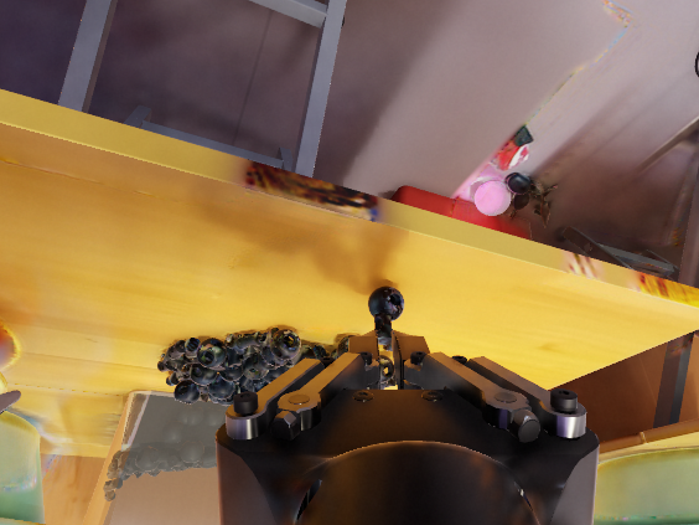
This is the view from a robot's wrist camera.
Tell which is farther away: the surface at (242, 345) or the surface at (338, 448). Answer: The surface at (242, 345) is deeper.
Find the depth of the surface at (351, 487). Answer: Estimated at 8.1 centimetres.
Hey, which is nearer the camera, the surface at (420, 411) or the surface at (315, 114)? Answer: It looks like the surface at (420, 411) is nearer.
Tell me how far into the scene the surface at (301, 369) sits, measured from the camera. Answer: Roughly 14.1 centimetres from the viewpoint.
